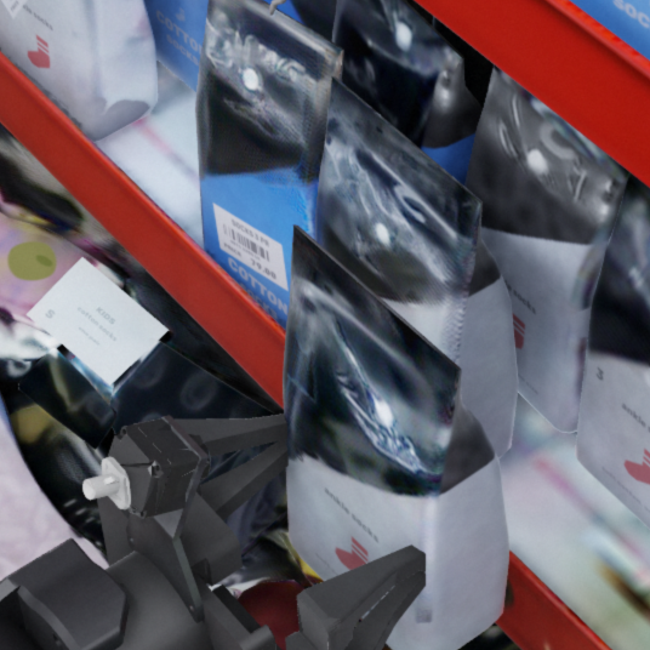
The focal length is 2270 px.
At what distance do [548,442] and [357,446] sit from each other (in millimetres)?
238

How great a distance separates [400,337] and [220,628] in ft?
0.418

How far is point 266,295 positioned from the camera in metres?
1.138

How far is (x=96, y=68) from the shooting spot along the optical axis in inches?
47.62

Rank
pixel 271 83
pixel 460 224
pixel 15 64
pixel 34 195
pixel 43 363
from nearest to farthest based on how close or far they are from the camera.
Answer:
pixel 460 224 → pixel 271 83 → pixel 15 64 → pixel 43 363 → pixel 34 195

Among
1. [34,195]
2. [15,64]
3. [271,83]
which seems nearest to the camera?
[271,83]

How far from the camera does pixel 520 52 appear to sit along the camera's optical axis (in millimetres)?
814

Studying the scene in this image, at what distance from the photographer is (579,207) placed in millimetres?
1009

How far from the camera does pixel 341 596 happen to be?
0.850 m

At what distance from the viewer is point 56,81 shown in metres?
1.232

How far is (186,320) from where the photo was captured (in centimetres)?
148.0

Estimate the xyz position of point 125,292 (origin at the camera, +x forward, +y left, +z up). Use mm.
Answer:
(1501, 132, 21)

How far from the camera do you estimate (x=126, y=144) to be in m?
1.249

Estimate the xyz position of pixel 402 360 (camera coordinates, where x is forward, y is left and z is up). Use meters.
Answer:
(0.837, -0.028, -0.013)

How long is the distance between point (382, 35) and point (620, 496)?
0.245 m

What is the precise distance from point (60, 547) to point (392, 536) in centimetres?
13.0

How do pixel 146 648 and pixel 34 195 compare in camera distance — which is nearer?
pixel 146 648

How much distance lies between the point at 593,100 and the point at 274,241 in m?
0.336

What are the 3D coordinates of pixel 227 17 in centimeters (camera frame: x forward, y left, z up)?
(105.9, 4.6, 14.3)

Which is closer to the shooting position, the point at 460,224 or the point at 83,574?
the point at 83,574

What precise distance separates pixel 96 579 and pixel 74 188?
42.3 cm

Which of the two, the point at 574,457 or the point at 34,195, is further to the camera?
the point at 34,195

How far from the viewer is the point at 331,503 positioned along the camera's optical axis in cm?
92.9
